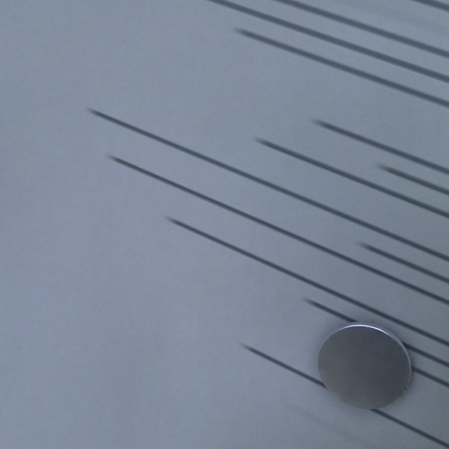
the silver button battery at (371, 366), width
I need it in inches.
Approximately 0.8 inches
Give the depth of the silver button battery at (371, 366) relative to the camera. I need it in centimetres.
Approximately 16.3 centimetres
